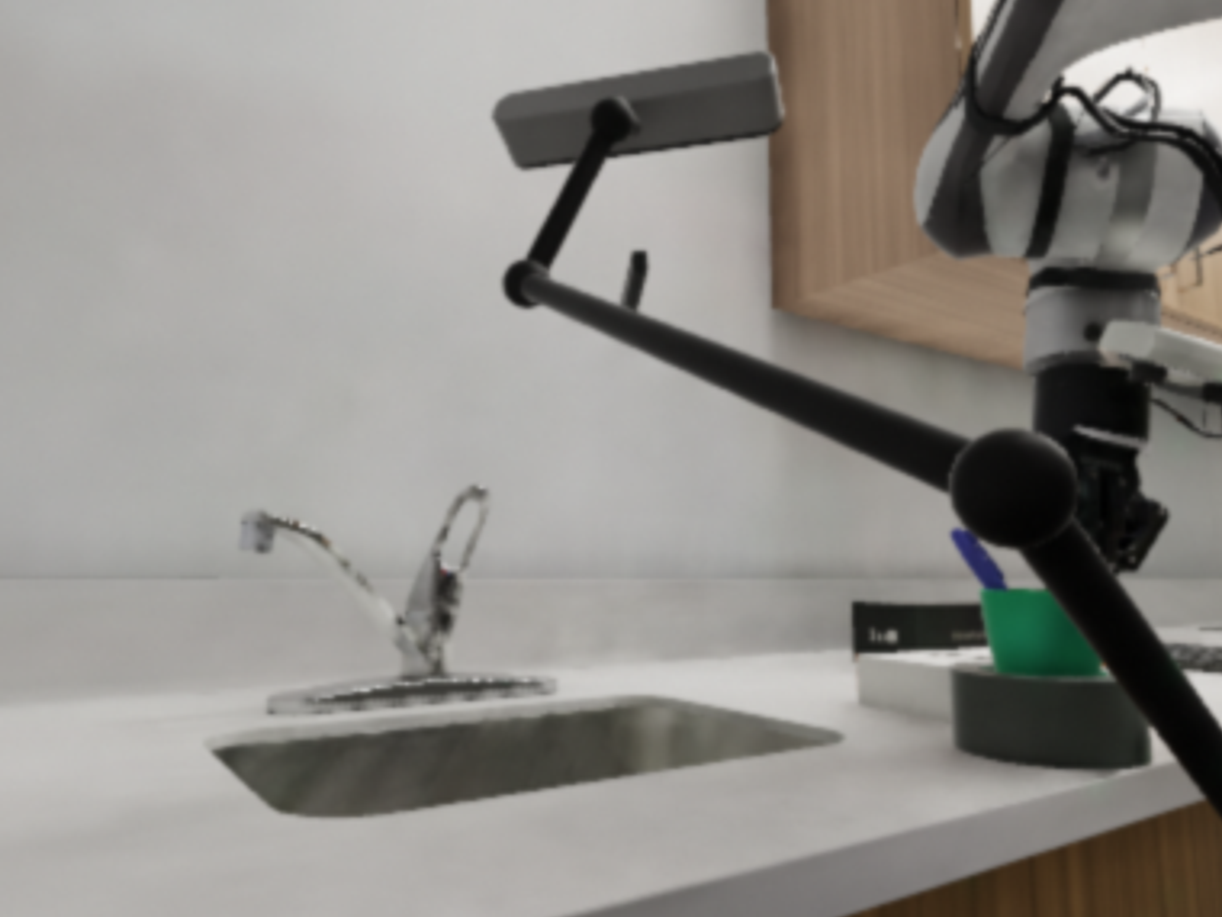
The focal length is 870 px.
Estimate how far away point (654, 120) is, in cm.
51.6
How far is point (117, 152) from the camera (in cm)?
80.6
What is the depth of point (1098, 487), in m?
0.59
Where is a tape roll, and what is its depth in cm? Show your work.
Position in the image: (988, 706)
Edges: (1046, 768), (1052, 676)
Apparent span = sqrt((1052 - 1046)^2 + (768 - 676)^2) = 92 px
True span ≈ 5.3 cm
Depth = focal length * true span / apparent span = 870 * 5.3 / 92 = 50.1 cm
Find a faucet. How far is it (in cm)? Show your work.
Position in the image: (332, 703)
Edges: (267, 702), (549, 678)
Apparent span = sqrt((549 - 267)^2 + (702 - 678)^2) = 283 px
True span ≈ 23.7 cm
Depth = focal length * true span / apparent span = 870 * 23.7 / 283 = 72.9 cm
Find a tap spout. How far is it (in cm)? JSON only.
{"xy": [368, 603], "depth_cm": 69.3}
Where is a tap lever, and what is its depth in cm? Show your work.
Position in the image: (426, 600)
Edges: (424, 636), (467, 485)
Apparent span = sqrt((467 - 424)^2 + (636 - 485)^2) = 157 px
True span ≈ 13.3 cm
Depth = focal length * true span / apparent span = 870 * 13.3 / 157 = 73.7 cm
